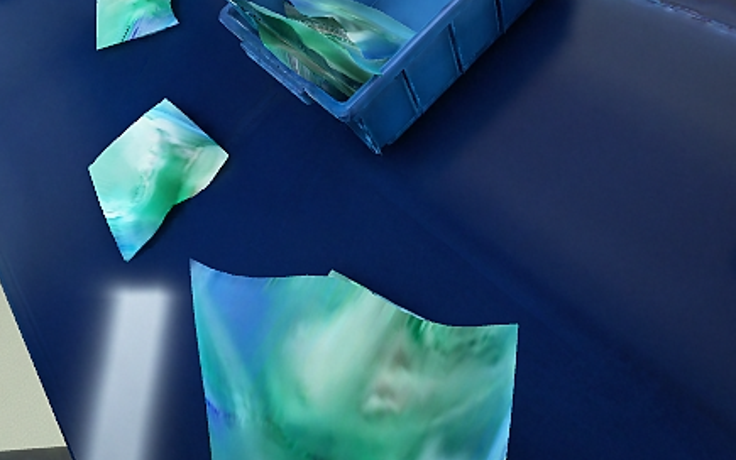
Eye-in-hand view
Looking through the camera, the surface at (538, 95) is about 21.1cm away.
The marbled green sheet at (131, 176) and the marbled green sheets at (373, 32) sit about 15.2cm from each other.
The estimated distance from the surface at (122, 48) to the surface at (530, 432) is 32.8cm.
The camera is separated from the surface at (625, 381) by 16.1cm.
Comparing how far the marbled green sheets at (373, 32) and the marbled green sheet at (131, 176) are from the camera, the nearer is the marbled green sheets.
